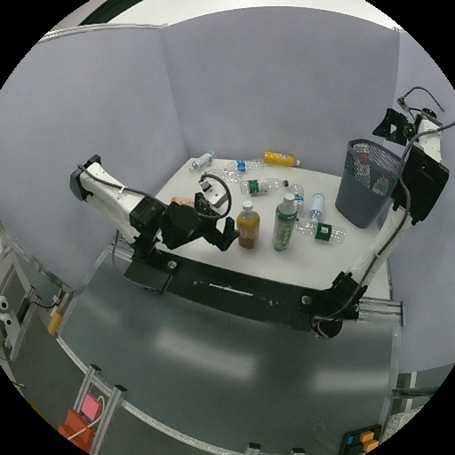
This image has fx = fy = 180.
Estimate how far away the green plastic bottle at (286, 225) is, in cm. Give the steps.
Real size ≈ 5.9 cm
Endpoints: (274, 224), (294, 227)
Apparent size = √((294 − 274)² + (227 − 224)²) = 20 px
Distance from the camera = focal length × real size ÷ apparent size = 180 × 5.9 ÷ 20 = 53.1 cm
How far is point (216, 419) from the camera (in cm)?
28.0
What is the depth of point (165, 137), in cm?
94.0
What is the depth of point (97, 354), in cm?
39.3
